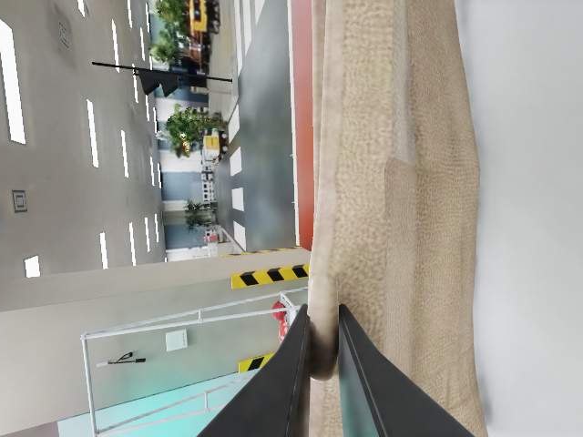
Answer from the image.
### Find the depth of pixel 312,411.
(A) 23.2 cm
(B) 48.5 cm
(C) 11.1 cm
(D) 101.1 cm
(C)

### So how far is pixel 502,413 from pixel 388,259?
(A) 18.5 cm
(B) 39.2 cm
(A)

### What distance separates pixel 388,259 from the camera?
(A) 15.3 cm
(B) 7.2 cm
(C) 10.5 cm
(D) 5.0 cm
(C)

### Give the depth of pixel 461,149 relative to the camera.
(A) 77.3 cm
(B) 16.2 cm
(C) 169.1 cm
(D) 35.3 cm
(B)

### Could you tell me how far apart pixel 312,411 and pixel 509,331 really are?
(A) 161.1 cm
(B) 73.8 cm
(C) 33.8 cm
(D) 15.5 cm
(D)

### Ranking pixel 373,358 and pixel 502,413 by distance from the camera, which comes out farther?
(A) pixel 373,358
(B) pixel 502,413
(B)

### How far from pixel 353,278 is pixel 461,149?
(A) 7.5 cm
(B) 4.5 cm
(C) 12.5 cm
(C)

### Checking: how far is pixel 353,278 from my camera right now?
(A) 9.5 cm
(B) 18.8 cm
(A)

